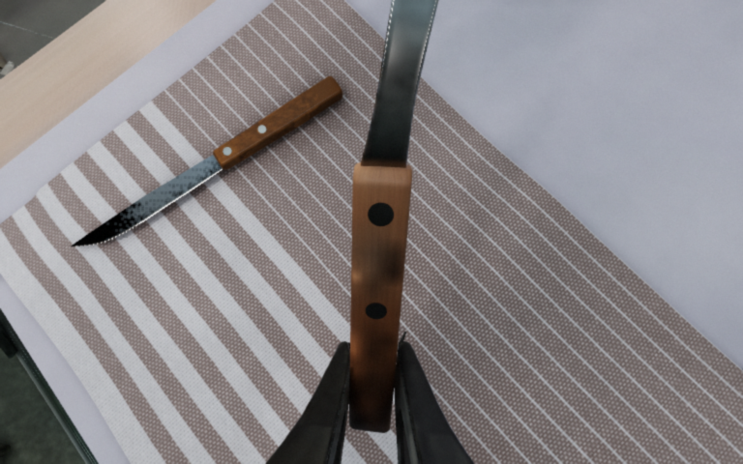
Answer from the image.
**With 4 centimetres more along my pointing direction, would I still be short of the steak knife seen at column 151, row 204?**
yes

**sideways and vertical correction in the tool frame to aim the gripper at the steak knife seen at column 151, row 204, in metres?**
Go 0.152 metres left and 0.010 metres up.

